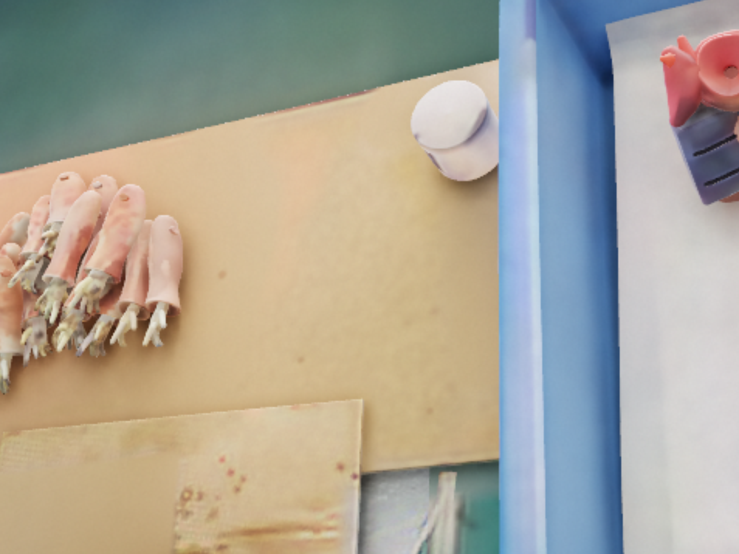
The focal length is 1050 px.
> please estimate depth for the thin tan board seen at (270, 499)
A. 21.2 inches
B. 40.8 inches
A
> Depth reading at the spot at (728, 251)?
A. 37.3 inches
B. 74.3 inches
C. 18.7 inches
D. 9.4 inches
C
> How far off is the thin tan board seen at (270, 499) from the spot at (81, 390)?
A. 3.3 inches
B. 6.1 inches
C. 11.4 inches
B
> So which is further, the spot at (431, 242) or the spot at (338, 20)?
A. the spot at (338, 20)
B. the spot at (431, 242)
A
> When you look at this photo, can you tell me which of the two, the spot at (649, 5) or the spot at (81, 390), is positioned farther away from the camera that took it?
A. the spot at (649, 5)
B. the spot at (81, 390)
B
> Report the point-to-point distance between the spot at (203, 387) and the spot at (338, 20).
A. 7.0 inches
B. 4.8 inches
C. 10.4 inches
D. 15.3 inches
C
